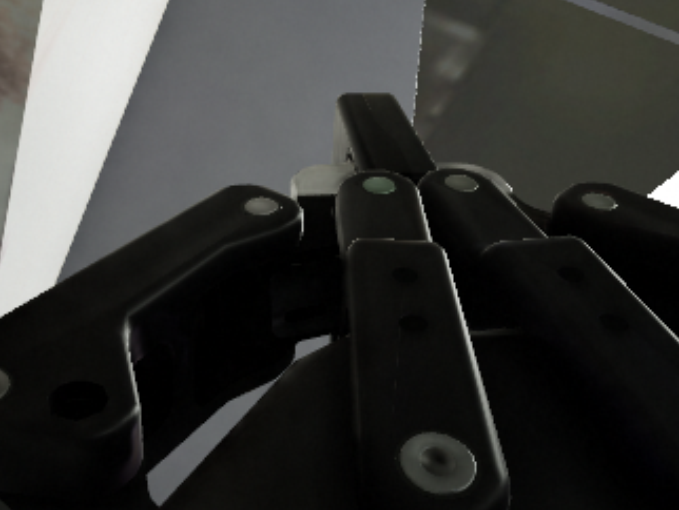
Q1. From the camera, how far is the spot at (68, 363)? Report lengths in centimeters. Leave out the unit.
A1. 8.7

Q2. between the spot at (481, 264) and the spot at (382, 359) which is further from camera
A2. spot at (481, 264)

Q3. Which is the more distant of the spot at (557, 479) and the spot at (251, 287)?
A3. spot at (251, 287)

Q4. Distance of the spot at (408, 456) from the lens? Report lengths in centimeters. Leave out the unit.
A4. 7.6

Q5. From the spot at (382, 359), how far is the spot at (555, 325)? Report lengths in centimeters. Leave out the unit.
A5. 2.1

